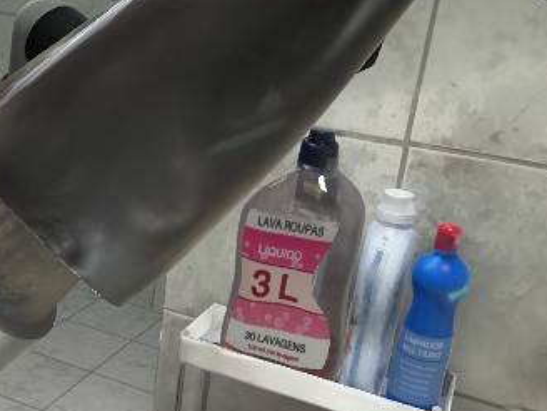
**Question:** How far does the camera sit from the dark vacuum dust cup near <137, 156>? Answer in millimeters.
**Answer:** 242

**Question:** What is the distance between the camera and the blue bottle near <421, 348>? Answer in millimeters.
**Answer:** 862

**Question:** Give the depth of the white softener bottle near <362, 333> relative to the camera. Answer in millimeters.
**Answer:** 879

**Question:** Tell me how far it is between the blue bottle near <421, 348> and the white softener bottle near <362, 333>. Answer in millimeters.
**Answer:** 68

